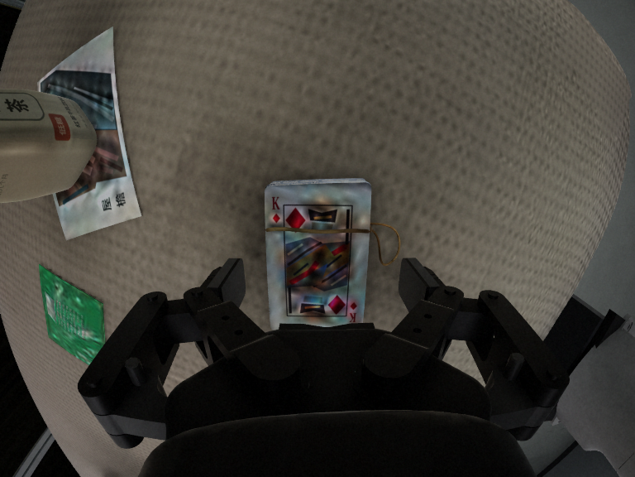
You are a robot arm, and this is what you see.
- Quick one: depth of the picture card at (x=82, y=70) in millimetres? Answer in a sentence.
- The z-distance from the camera to the picture card at (x=82, y=70) is 124 mm.
- Report the depth difference of point (x=583, y=254) with respect to point (x=113, y=100). In millimetres, please. Answer in a sentence.
- The depth of point (x=583, y=254) minus the depth of point (x=113, y=100) comes out to 38 mm.
- For this image, determine the depth of the green packet at (x=79, y=314). In millimetres, please. Answer in a sentence.
- Along the camera's viewing axis, the green packet at (x=79, y=314) is 179 mm out.
